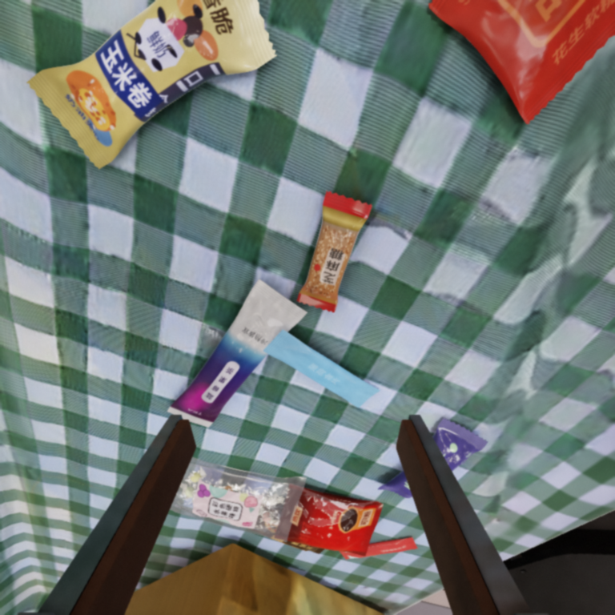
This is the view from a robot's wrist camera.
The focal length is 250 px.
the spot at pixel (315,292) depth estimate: 17 cm.
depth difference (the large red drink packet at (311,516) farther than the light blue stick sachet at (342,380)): 7 cm.
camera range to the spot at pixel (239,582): 30 cm.
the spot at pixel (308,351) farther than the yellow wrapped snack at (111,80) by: 7 cm.
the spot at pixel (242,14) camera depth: 11 cm.
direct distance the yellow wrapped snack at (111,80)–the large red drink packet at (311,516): 37 cm.
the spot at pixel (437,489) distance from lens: 7 cm.
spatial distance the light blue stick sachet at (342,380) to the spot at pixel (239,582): 31 cm.
